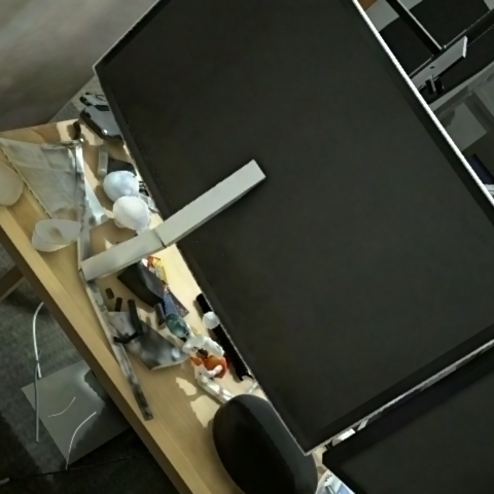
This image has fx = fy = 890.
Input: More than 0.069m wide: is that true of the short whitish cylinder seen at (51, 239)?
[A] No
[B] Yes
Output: A
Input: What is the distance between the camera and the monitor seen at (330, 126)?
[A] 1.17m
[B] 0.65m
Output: A
